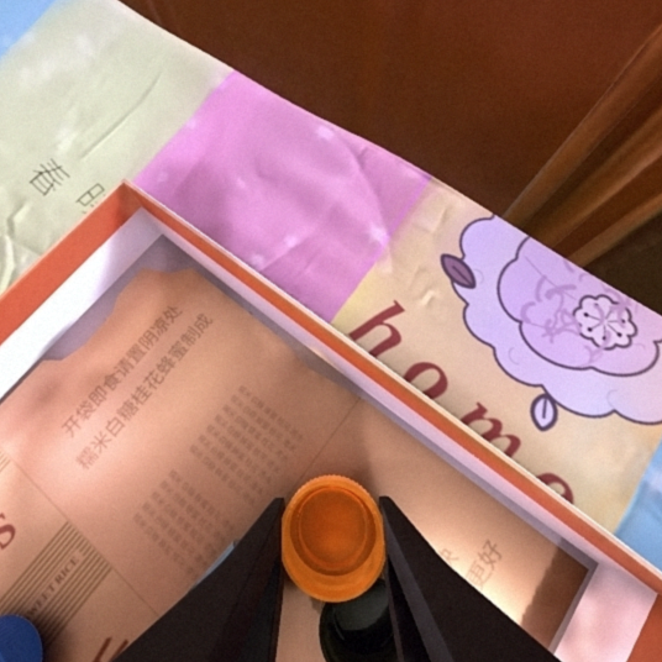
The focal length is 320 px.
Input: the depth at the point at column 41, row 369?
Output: About 134 millimeters
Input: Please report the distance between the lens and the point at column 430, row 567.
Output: About 62 millimeters
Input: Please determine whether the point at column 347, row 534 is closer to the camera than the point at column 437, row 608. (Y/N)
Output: N
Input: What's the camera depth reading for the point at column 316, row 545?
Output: About 99 millimeters
